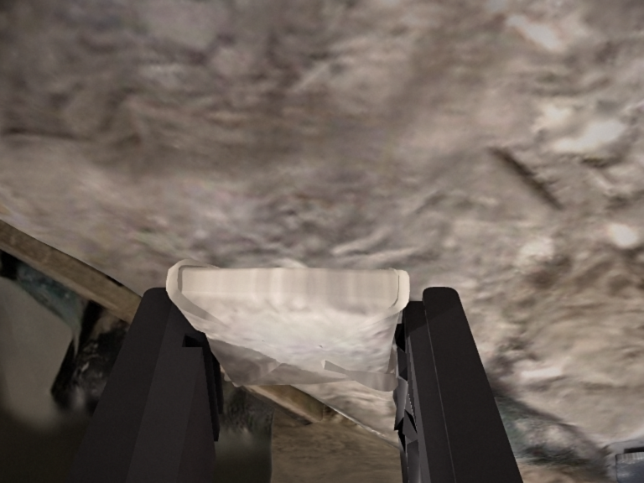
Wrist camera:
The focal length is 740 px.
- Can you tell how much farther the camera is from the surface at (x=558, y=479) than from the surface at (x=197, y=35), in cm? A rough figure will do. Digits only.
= 17
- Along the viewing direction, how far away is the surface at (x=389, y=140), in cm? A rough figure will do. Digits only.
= 20
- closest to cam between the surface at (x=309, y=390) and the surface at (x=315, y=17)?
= surface at (x=315, y=17)
